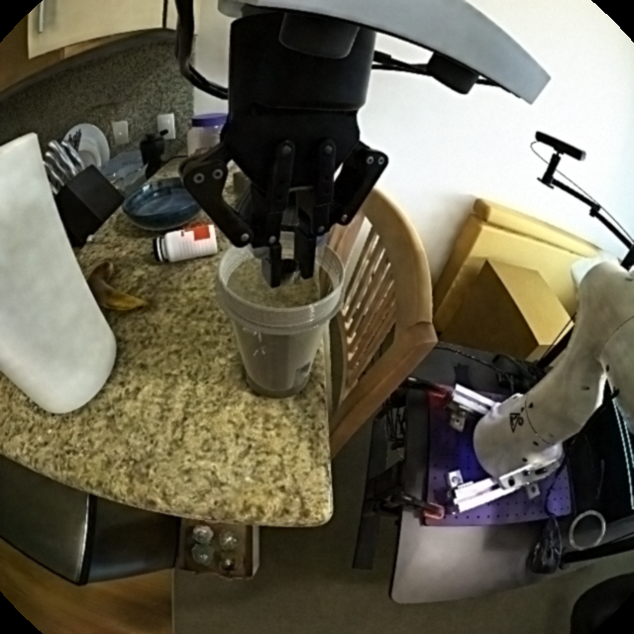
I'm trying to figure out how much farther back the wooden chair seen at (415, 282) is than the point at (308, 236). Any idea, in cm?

about 17.8 centimetres

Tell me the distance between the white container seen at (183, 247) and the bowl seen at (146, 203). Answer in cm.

about 24.8 centimetres

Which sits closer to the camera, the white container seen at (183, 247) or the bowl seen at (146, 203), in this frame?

the white container

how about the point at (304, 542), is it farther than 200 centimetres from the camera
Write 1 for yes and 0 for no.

0

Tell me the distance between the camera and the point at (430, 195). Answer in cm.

about 120.2 centimetres

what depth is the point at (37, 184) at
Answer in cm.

about 13.9 centimetres

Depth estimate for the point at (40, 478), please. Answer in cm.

about 37.2 centimetres

